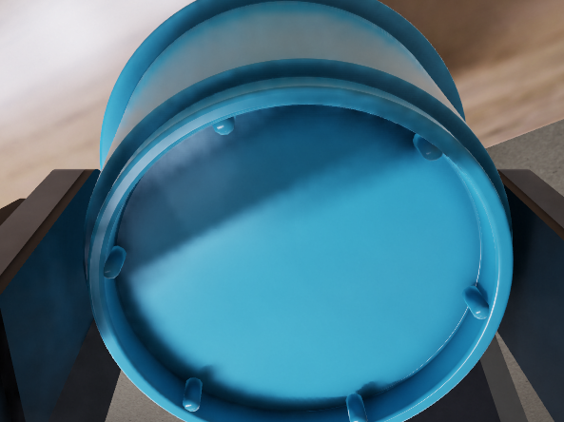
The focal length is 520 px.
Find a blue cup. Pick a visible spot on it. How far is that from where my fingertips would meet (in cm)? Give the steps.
Where the fingertips would meet: at (289, 223), depth: about 8.9 cm
Blue cup: at (261, 192), depth: about 6.8 cm
Ahead = object depth - fingertip depth = 6.8 - 8.9 = -2.1 cm
Right of the fingertips: about -0.5 cm
Down from the fingertips: about -0.7 cm
Distance = sqrt(ahead^2 + right^2 + down^2) = sqrt((-2.1)^2 + (-0.5)^2 + (-0.7)^2) = 2.3 cm
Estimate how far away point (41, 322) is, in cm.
6.3
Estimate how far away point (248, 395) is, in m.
0.080
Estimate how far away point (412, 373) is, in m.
0.079
